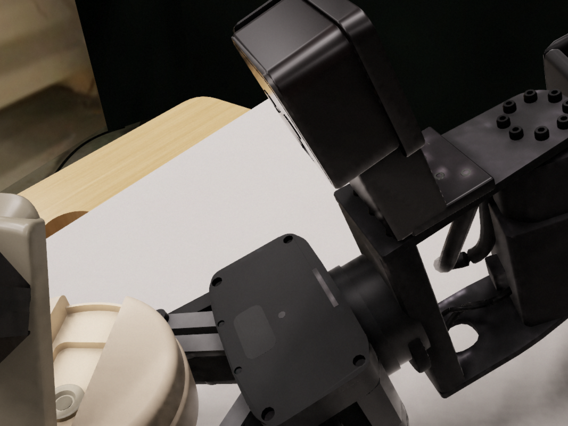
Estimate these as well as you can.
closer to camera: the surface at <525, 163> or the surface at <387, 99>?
the surface at <387, 99>

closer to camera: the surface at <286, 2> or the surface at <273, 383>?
the surface at <286, 2>

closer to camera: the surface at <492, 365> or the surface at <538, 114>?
the surface at <538, 114>

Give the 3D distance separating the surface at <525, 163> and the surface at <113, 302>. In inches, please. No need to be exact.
roughly 11in

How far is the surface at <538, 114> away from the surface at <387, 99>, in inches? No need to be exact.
roughly 3in

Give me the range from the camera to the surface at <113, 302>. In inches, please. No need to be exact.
roughly 15in

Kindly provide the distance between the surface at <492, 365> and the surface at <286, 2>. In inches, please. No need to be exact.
roughly 7in

